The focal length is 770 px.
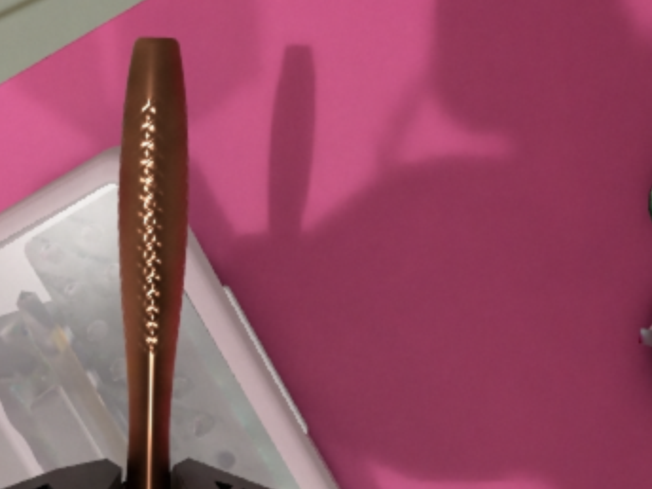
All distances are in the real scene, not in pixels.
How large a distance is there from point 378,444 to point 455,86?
0.285ft

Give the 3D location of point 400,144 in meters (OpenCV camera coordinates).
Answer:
(0.016, -0.023, 0.184)

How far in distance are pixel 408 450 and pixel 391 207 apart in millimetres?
60

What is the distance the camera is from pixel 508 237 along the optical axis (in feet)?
0.619

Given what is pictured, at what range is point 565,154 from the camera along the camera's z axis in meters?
0.187

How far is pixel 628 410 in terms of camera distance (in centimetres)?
19.7

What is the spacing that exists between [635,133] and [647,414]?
6.6 cm

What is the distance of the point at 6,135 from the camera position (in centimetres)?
17.6

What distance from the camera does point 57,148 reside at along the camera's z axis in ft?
0.582

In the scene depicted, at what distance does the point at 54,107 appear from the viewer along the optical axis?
176 millimetres

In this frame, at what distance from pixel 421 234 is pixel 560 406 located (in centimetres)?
5.3

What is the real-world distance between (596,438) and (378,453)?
51 mm

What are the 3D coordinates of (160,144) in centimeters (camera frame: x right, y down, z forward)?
(-2.1, -1.3, 9.6)

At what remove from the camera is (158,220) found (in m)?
0.098

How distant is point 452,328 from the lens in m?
0.191

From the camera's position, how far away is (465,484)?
0.197 metres

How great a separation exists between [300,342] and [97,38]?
87 mm

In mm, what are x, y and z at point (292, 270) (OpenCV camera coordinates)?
(-9, 6, 186)
